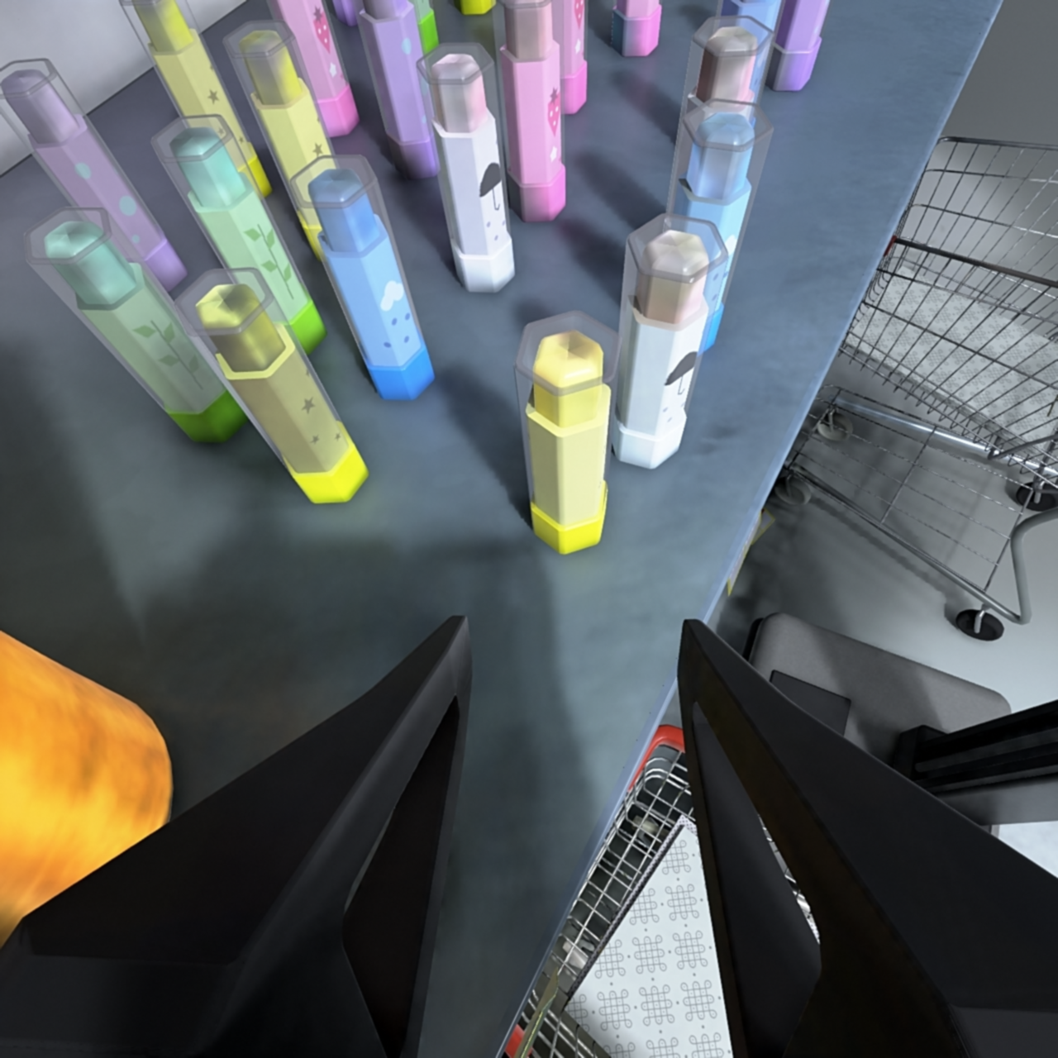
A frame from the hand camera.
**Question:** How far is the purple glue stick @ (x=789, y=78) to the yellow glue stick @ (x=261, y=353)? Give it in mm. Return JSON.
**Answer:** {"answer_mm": 284}

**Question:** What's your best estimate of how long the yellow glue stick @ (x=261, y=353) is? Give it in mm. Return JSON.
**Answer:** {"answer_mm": 76}

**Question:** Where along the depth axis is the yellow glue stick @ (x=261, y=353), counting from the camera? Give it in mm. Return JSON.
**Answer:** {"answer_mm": 144}

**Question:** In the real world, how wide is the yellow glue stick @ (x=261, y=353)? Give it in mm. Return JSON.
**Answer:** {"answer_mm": 21}

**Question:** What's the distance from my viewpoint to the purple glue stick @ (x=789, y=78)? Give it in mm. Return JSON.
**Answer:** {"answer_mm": 286}

